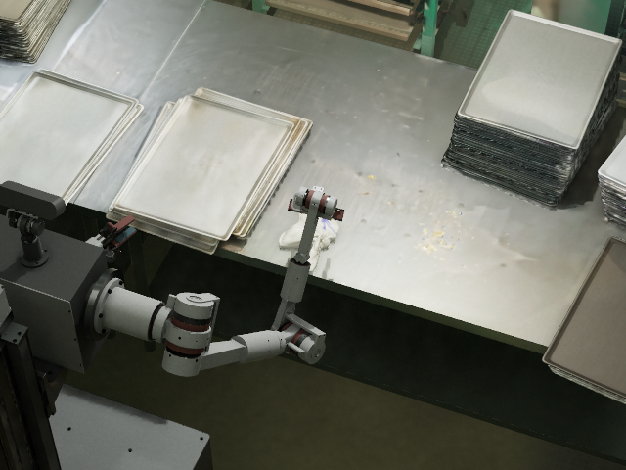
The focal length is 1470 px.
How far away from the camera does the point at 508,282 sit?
3.818 metres

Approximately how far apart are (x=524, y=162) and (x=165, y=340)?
3.957ft

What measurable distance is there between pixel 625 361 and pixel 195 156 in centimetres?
127.5

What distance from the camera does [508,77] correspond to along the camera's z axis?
4.086 m

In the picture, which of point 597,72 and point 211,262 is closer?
point 597,72

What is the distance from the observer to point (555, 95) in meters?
4.041

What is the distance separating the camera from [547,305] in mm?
3771

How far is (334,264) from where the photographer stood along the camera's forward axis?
3.855 metres

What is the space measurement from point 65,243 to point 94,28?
1.299 metres

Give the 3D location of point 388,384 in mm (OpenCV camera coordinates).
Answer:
(225, 443, 4372)

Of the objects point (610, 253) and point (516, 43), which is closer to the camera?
point (610, 253)

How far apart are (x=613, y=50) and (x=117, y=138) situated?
4.656 feet

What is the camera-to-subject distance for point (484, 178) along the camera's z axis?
4031 millimetres

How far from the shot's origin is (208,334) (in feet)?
10.681

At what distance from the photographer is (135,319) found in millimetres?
3255

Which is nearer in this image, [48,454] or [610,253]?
[48,454]

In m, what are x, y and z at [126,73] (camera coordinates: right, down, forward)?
(-0.546, -0.471, 4.317)
